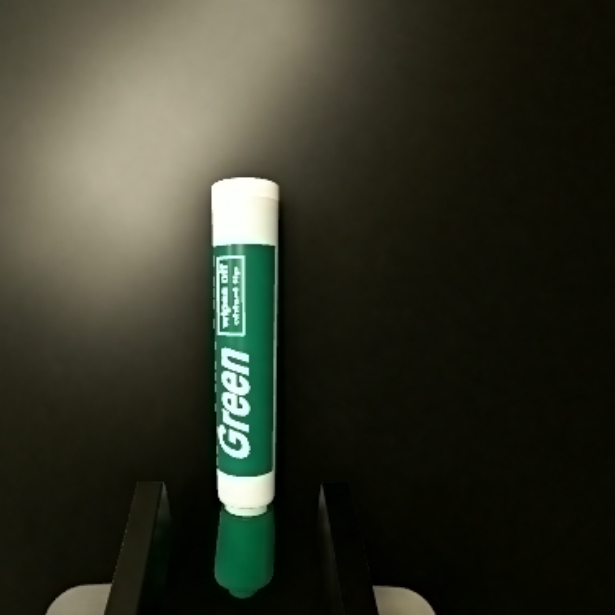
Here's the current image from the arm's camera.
How broad is the green whiteboard marker near (238,384)?
About 1.7 cm.
how long the green whiteboard marker near (238,384) in real life
About 9.2 cm.
What's the range from the camera to the green whiteboard marker near (238,384)?
About 12.2 cm.
